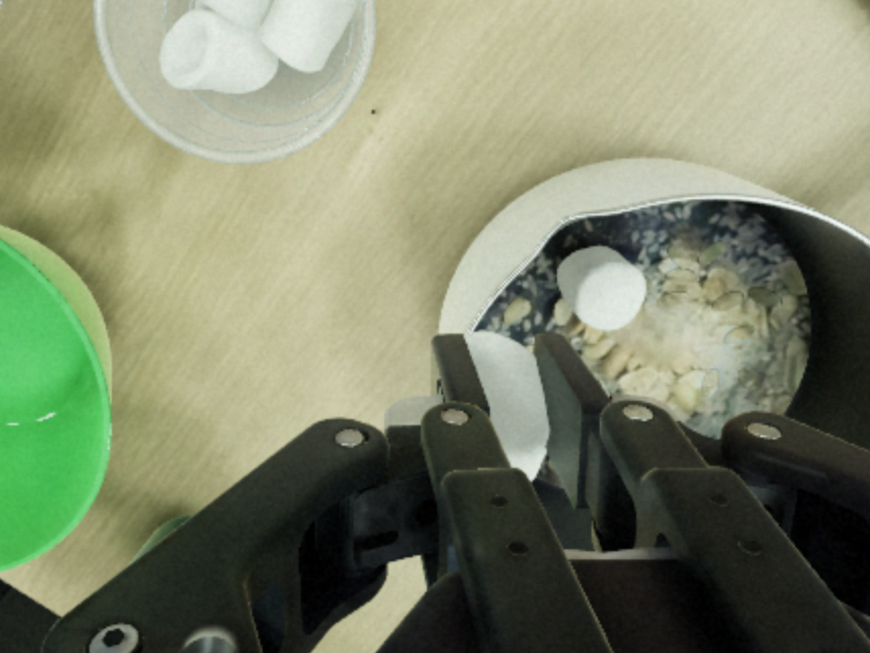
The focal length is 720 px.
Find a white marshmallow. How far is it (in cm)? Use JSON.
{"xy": [218, 49], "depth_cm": 25.6}
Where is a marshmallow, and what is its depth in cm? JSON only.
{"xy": [588, 291], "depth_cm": 27.1}
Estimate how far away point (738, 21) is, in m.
0.275
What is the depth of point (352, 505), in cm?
11.1
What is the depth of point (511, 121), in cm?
29.2
